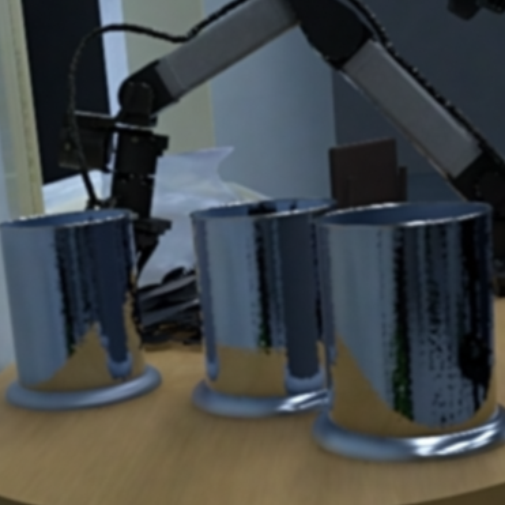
Question: how wide would u say the silver metal container seen at 376,323 is
[cm]
Answer: 12.3cm

Question: What is the distance between the camera and the silver metal container seen at 376,323? [cm]
Answer: 74.8cm

